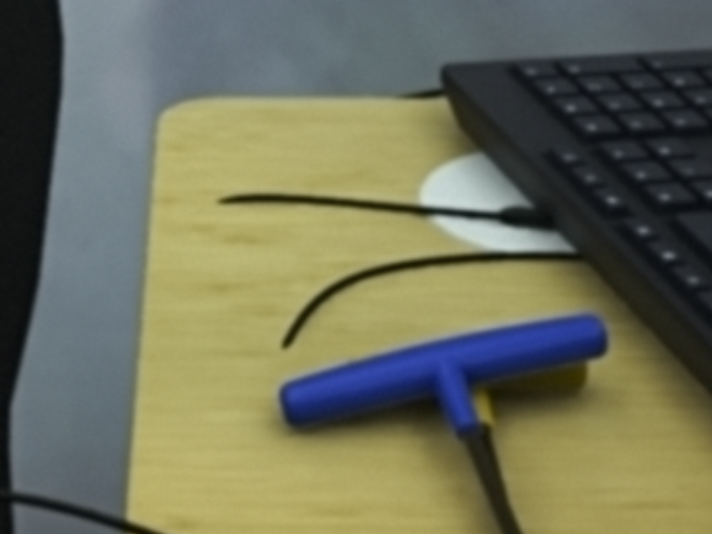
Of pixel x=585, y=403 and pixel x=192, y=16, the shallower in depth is pixel x=585, y=403.
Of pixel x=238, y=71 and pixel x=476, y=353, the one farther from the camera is pixel x=238, y=71.
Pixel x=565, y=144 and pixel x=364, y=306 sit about 12cm from each other.
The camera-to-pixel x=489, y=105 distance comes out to 89cm.
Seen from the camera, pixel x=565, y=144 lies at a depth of 86cm.
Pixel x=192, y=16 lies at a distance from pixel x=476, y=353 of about 55cm.
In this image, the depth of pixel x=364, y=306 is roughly 79cm.
